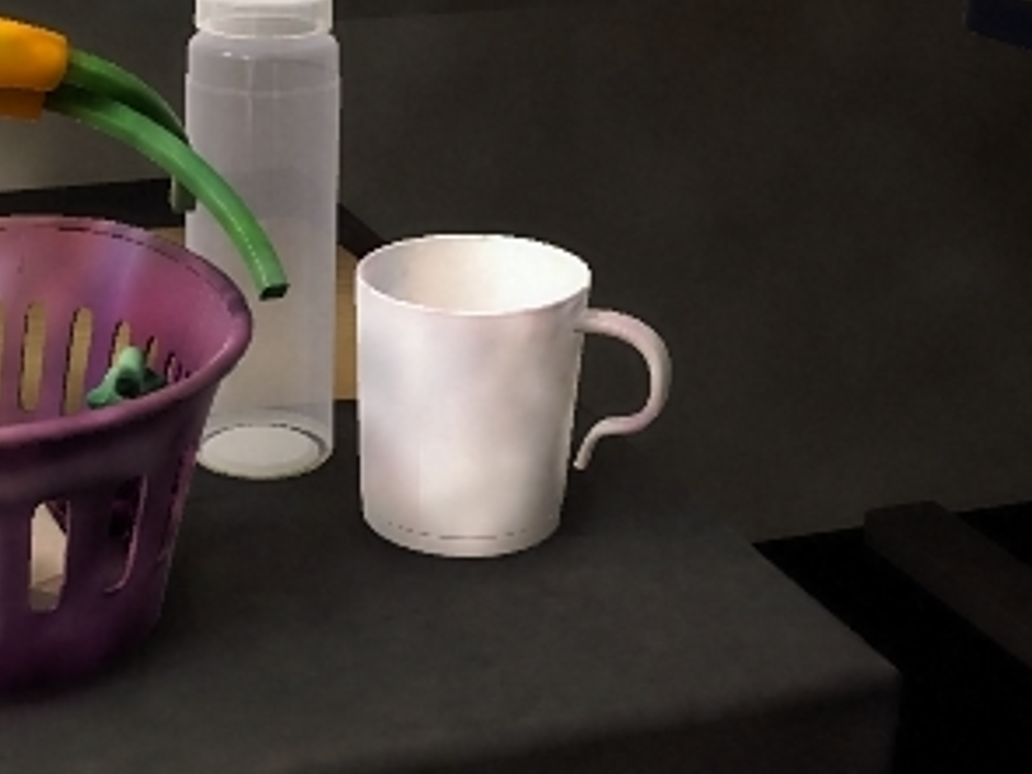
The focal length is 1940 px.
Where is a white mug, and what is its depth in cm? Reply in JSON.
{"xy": [435, 390], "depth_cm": 58.6}
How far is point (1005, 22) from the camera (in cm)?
61.2
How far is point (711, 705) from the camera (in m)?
0.527
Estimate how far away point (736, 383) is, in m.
1.833
